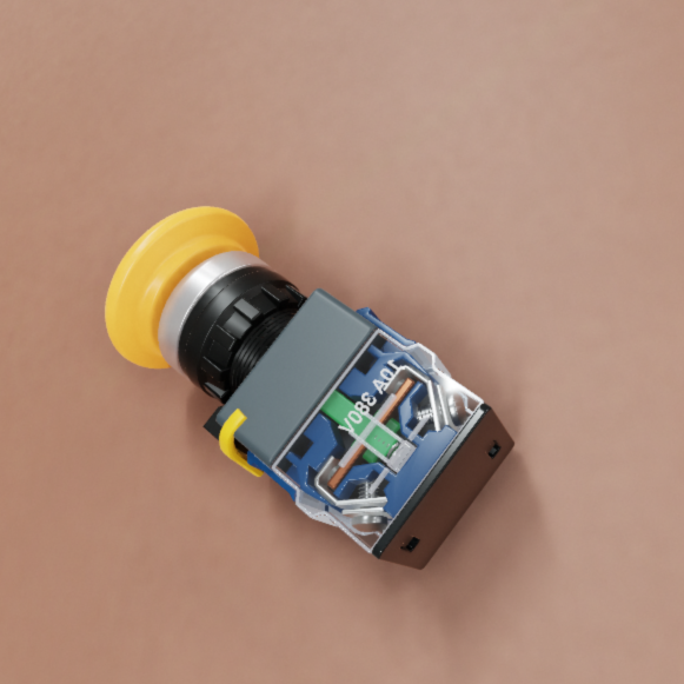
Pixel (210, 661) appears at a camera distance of 6 inches.
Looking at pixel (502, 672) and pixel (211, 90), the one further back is pixel (211, 90).
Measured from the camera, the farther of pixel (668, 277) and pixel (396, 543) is pixel (668, 277).
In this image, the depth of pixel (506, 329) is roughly 6 inches.
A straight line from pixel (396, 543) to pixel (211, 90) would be 6 inches long.
